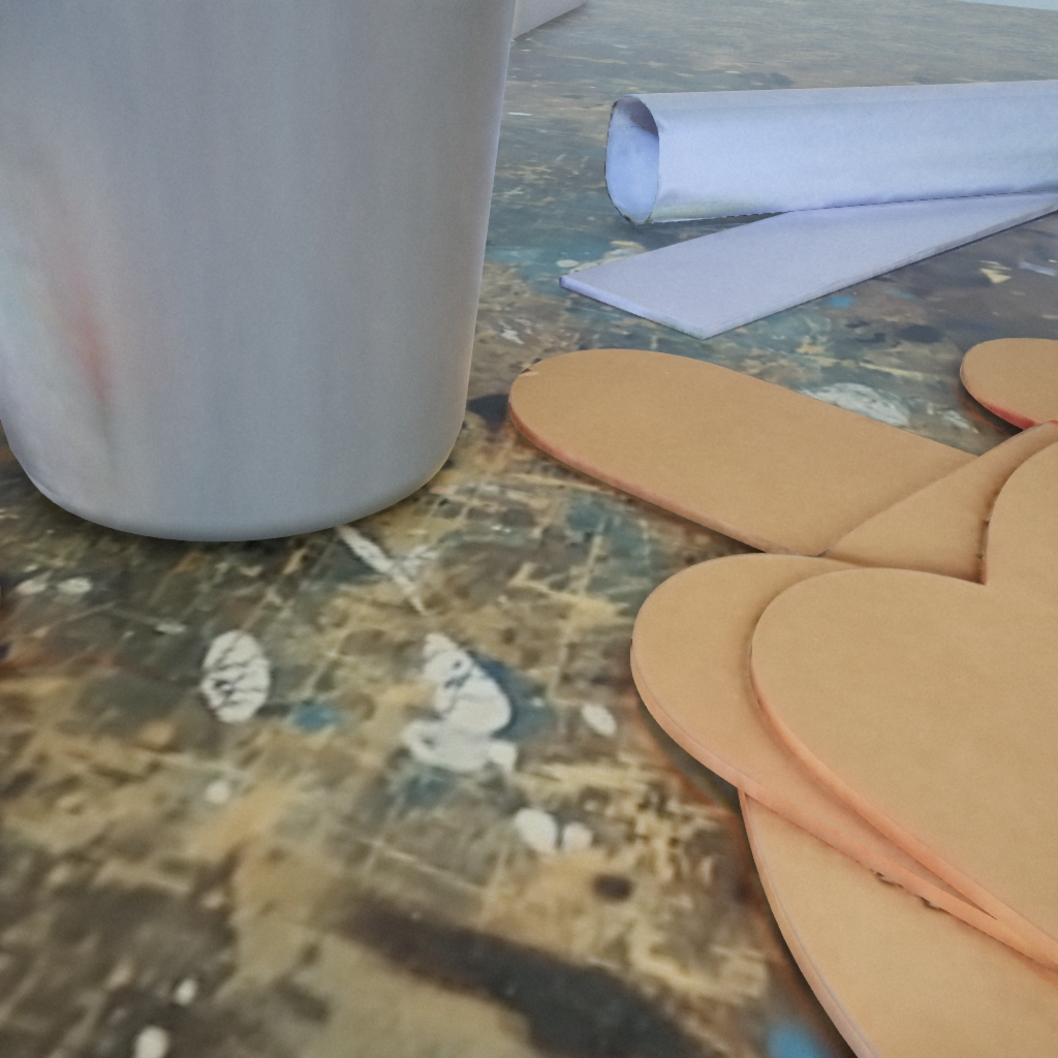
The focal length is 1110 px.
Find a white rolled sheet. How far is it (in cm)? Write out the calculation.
Position in the image: (830, 130)
Edges: (829, 88), (833, 207)
Size in pixels = √((833 − 829)² + (207 − 88)²) = 119 px
Real size ≈ 4.1 cm
Distance from the camera = focal length × real size / size in pixels = 1110 × 4.1 / 119 = 38.2 cm
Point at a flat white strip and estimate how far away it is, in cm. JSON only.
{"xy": [789, 262], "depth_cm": 35.9}
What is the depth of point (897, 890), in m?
0.144
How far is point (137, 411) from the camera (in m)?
0.189
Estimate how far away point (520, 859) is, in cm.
15.2
